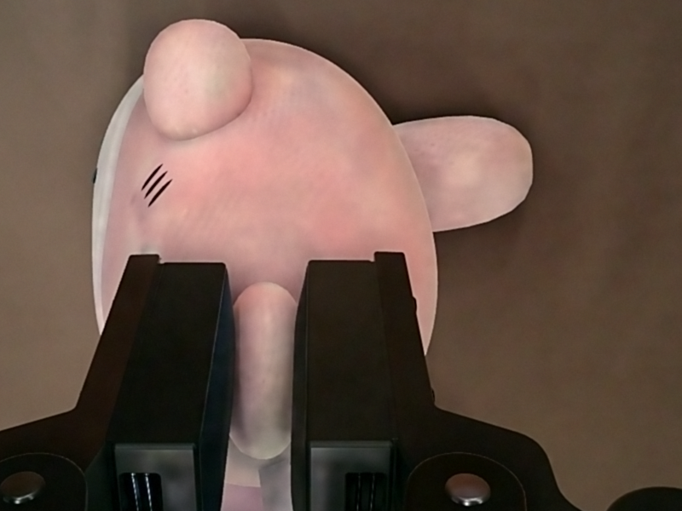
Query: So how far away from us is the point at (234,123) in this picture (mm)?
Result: 172 mm
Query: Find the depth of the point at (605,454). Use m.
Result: 0.287 m
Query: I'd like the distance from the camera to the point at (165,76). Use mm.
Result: 167 mm
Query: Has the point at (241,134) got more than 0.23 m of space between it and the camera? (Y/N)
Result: N
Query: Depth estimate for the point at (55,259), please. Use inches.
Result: 9.7 in
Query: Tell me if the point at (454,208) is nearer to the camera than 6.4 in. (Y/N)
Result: N
